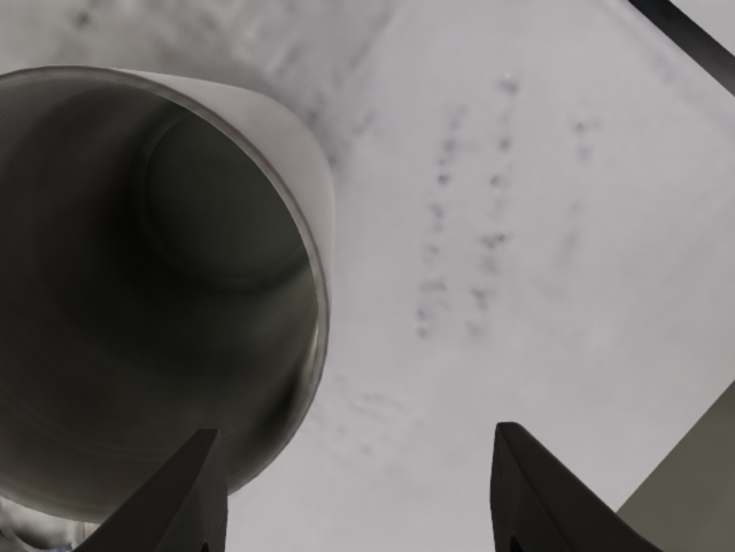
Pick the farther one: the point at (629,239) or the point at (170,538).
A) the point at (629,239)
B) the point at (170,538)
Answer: A
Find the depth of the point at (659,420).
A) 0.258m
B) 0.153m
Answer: A
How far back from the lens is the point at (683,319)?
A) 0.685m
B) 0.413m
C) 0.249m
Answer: C
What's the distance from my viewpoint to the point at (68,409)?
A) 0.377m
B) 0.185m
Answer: B
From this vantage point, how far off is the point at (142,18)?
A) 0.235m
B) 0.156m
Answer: A
